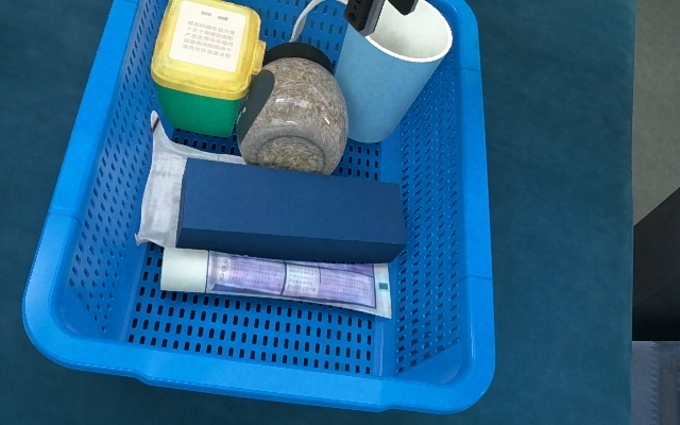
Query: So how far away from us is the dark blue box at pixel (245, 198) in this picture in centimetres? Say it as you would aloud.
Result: Fifty-one centimetres.
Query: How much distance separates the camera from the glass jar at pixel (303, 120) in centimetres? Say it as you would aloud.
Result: Fifty-one centimetres.
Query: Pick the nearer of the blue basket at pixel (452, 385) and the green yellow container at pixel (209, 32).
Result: The blue basket.
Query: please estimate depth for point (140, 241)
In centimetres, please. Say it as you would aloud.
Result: Fifty-one centimetres.
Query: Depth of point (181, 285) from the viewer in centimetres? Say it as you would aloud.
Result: Forty-nine centimetres.
